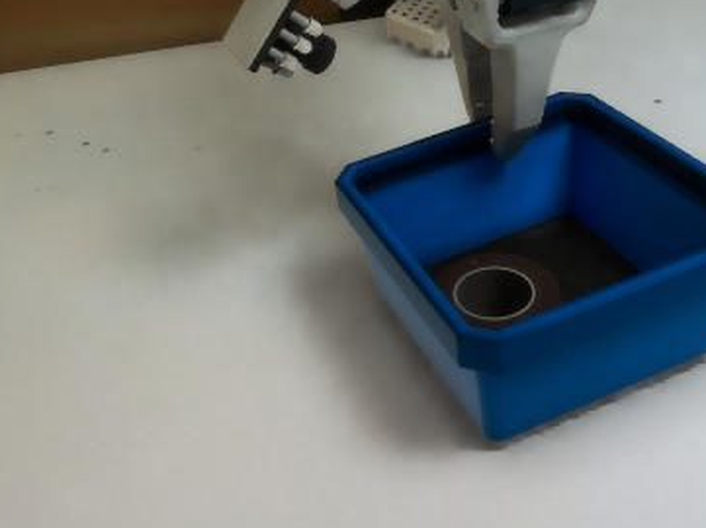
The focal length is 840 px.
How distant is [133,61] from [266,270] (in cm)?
28.4

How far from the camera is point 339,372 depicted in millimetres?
314

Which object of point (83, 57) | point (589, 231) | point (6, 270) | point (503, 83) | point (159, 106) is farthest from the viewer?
point (83, 57)

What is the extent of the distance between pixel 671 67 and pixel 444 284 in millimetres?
271

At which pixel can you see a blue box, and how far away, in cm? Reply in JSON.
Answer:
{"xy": [624, 239], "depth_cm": 33.1}

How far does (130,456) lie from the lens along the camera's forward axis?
29.2cm

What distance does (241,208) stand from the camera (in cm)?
41.3

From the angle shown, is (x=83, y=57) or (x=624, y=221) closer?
(x=624, y=221)

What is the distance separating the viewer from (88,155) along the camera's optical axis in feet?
1.562

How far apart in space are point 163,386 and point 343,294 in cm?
8.3

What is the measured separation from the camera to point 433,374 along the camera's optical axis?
1.013 feet

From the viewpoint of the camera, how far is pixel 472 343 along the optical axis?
9.31 inches

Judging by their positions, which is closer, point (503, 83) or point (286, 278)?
point (503, 83)

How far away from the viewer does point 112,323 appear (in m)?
0.351

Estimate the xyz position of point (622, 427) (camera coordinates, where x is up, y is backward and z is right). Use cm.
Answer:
(-5.4, -28.1, 8.9)

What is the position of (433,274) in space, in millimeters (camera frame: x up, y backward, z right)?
(-4, -341, 32)

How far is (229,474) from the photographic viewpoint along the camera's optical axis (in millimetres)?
281

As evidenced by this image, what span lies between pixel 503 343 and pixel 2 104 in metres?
0.437
